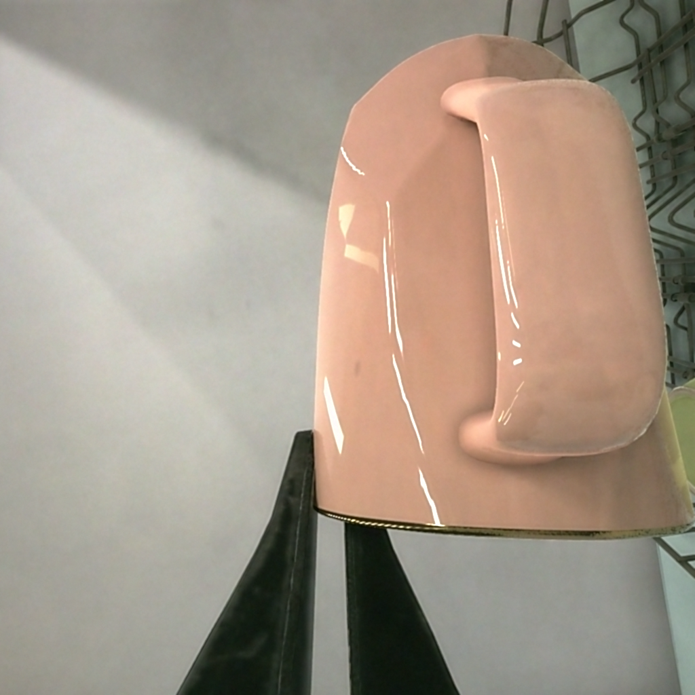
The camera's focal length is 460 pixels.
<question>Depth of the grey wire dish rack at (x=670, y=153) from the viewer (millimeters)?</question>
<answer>359</answer>
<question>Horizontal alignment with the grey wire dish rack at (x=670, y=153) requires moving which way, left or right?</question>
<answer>right</answer>
